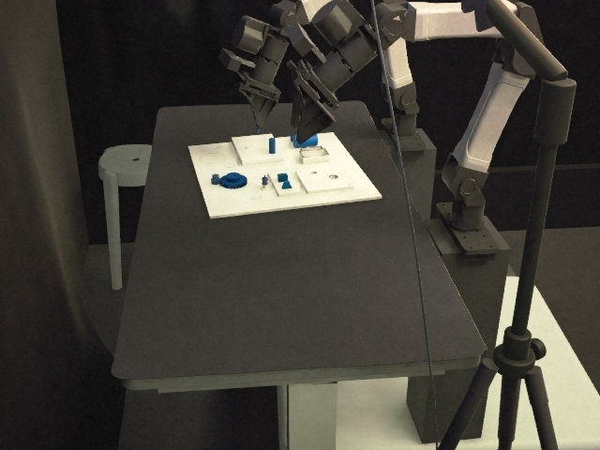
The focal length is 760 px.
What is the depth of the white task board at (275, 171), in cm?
183.5
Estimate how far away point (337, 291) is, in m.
1.372
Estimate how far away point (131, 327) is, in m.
1.276
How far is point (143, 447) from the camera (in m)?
2.172
